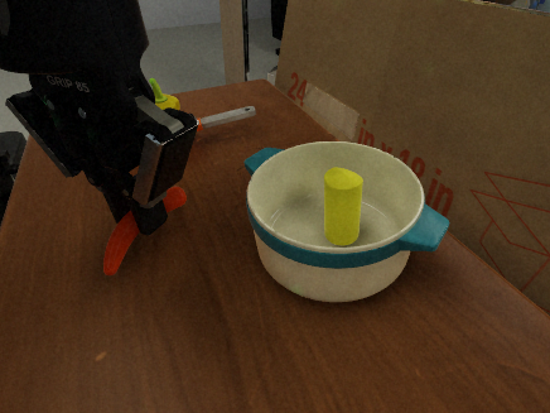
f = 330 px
**Question:** What's the distance from my viewpoint to the yellow cylinder located at [338, 207]?
**Answer:** approximately 23.1 cm

**Question:** Which sits in front relative to the camera, the white pot located at [390, 205] or the point at [265, 355]?
**Answer:** the point at [265, 355]

**Question:** The point at [341, 115] is how far from the camera?
**Answer:** approximately 41.2 cm

**Question:** The point at [384, 38] is how far from the camera?
**Answer:** approximately 32.0 cm

**Question:** How far is the white pot located at [390, 205] to the yellow cylinder located at [338, 207]?
**Answer:** approximately 6.4 cm

